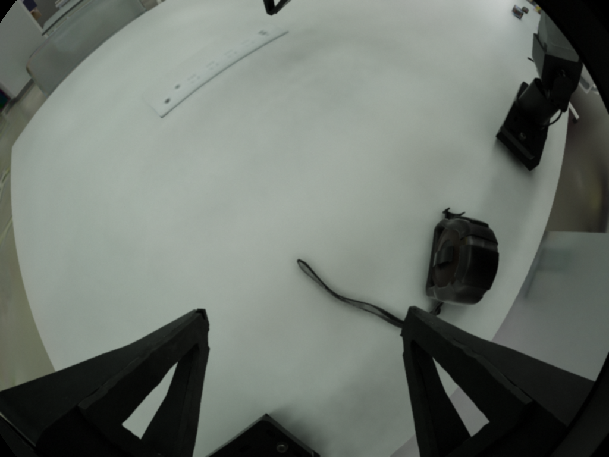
When the rectangular panel at pixel (x=222, y=50) and the black rounded gadget at pixel (x=467, y=249) are compared by distance to the camera, the closer is the black rounded gadget.
When the spot at (x=562, y=337) and the spot at (x=82, y=68) are compared by distance to the camera, the closer is the spot at (x=562, y=337).
When the spot at (x=348, y=400) and the spot at (x=432, y=121) are compared by distance to the camera, the closer is the spot at (x=348, y=400).
Seen from the camera, the spot at (x=372, y=316) lies at a depth of 0.254m.
Between the black rounded gadget at pixel (x=467, y=249) and the rectangular panel at pixel (x=222, y=50), the distance is 0.507m.
The z-distance from the camera to the spot at (x=71, y=297) is 0.270m.
Looking through the camera, the spot at (x=250, y=385) is about 0.238m away.
